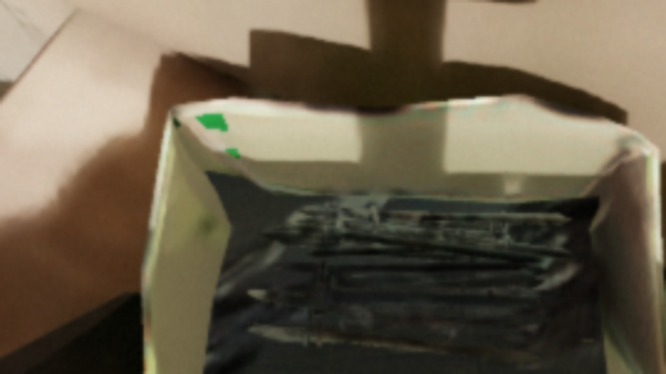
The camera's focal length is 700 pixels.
- Estimate how much forward motion is left before the fingertips draw level with the dark nails at x=243, y=283. Tell me briefly.
- 0.3 in ahead.
- How far is the point at x=496, y=219 in front of your fingers, counting only the direction they point? Answer in a sentence.
- I'd say 0.5 in.
- Find: distance between gripper tips and the point at x=350, y=65. Answer in a sentence.
- I'd put it at 2.3 in.
